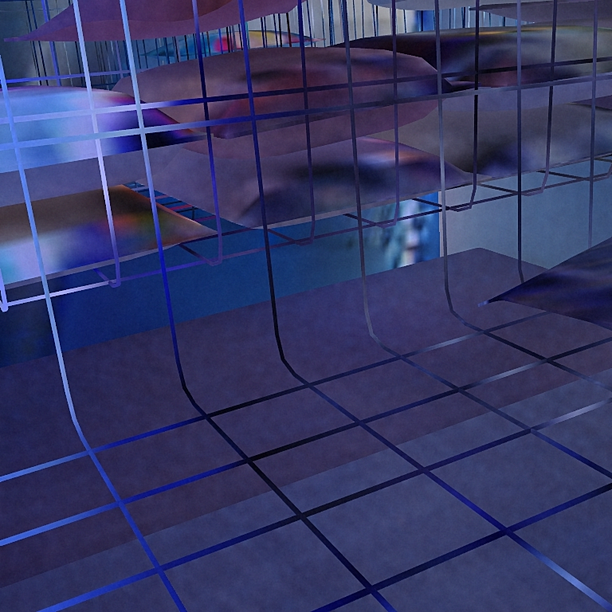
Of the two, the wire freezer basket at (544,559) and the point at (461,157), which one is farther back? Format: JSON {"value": "point at (461,157)"}
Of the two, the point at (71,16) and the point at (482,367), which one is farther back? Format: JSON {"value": "point at (482,367)"}
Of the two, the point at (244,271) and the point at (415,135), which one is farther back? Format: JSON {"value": "point at (244,271)"}
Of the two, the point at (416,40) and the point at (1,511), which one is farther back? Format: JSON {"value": "point at (1,511)"}
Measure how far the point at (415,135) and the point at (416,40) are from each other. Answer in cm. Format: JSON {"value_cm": 3.5}
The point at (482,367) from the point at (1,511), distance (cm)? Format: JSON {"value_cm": 32.6}
